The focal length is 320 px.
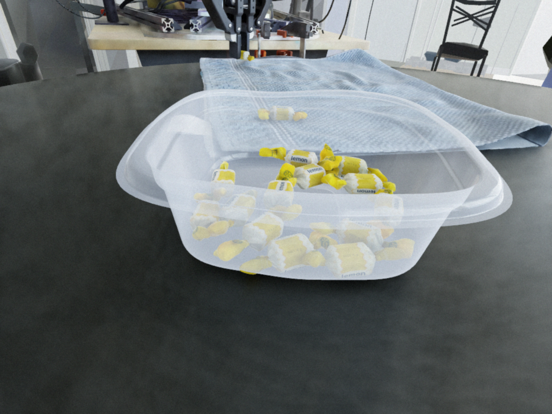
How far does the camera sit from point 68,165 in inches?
9.60

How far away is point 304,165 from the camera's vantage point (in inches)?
9.47

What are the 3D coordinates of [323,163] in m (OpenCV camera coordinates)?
(0.035, -0.032, 0.236)

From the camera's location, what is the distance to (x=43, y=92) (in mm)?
395

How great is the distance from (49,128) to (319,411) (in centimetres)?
33.3

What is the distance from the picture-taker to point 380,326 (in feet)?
0.45

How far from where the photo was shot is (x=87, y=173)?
0.23 meters

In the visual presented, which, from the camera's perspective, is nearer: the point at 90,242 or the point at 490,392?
the point at 490,392

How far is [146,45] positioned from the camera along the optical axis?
2.202 feet

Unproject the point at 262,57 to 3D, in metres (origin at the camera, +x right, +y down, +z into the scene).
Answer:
(-0.026, -0.284, 0.610)

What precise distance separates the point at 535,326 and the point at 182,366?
0.15 metres

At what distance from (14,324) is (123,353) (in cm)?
5.0

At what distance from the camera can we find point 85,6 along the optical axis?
1057 millimetres

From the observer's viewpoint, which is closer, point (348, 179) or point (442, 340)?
point (442, 340)

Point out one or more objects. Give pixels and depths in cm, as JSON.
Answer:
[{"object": "sweet", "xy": [364, 183], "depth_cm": 21.6}]

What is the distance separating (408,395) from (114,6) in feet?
3.56

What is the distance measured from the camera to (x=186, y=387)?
11.4 centimetres

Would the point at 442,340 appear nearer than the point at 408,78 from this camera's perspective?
Yes
